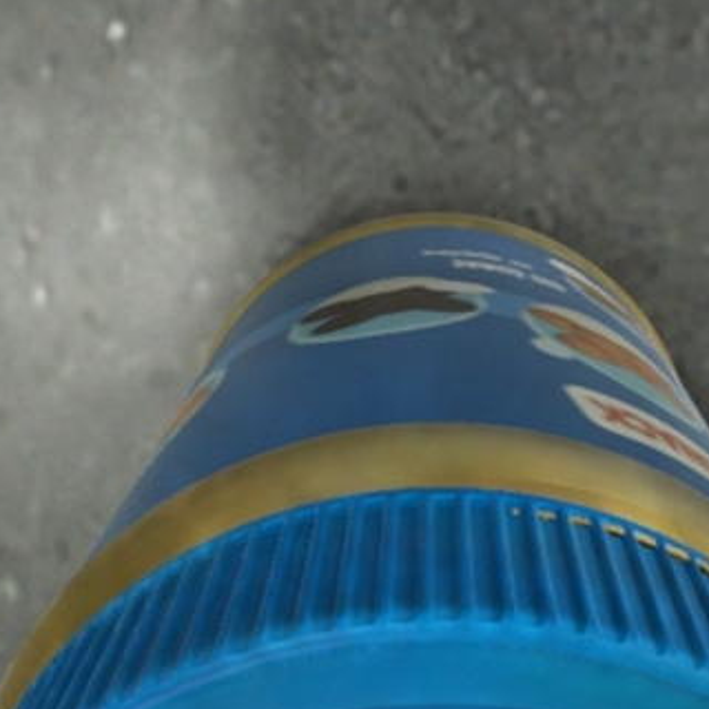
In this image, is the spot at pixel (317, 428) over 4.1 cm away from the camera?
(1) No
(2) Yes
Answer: 2
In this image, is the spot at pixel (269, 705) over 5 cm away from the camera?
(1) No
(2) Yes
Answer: 2
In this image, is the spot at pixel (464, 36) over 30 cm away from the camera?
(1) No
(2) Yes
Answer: 1
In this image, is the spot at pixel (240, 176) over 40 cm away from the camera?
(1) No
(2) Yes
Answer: 1
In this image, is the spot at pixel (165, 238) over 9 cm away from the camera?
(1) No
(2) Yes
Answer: 2
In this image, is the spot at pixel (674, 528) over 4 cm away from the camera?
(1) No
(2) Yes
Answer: 2
